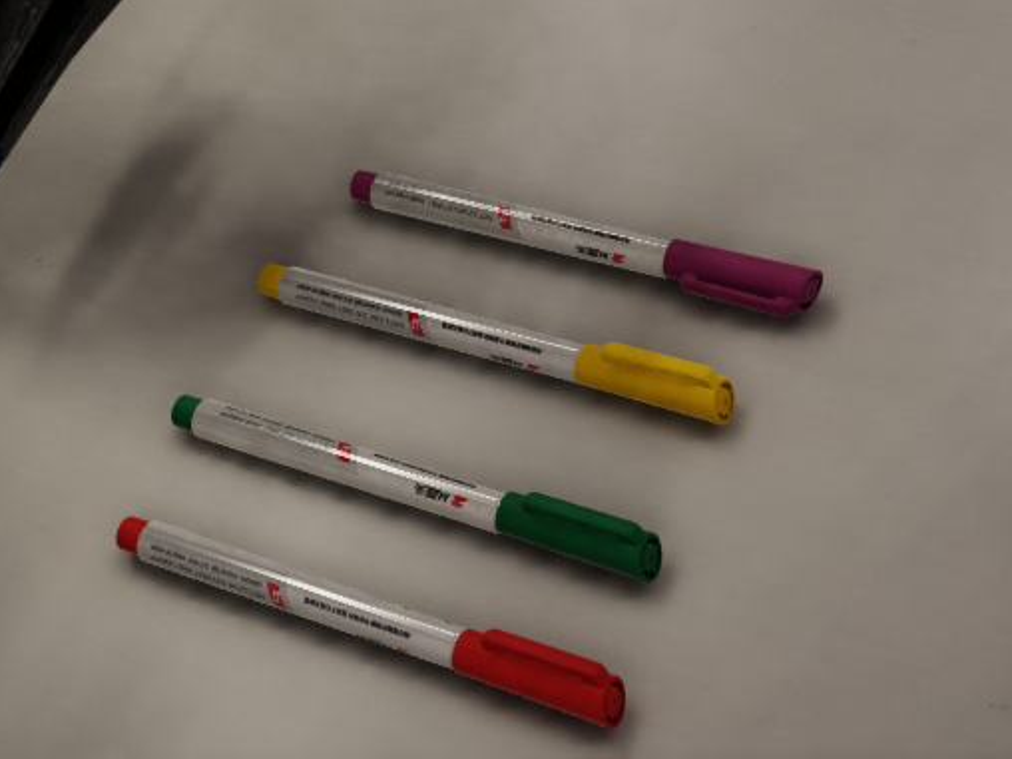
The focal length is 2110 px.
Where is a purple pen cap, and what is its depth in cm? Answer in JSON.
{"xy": [712, 271], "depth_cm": 56.1}
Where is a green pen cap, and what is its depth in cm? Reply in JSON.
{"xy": [634, 546], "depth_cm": 50.6}
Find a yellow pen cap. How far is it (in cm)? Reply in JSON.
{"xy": [622, 379], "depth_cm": 54.3}
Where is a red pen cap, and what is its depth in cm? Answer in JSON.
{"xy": [572, 674], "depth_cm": 48.6}
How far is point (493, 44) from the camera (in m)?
0.652
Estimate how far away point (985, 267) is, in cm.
55.8
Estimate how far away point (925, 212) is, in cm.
57.5
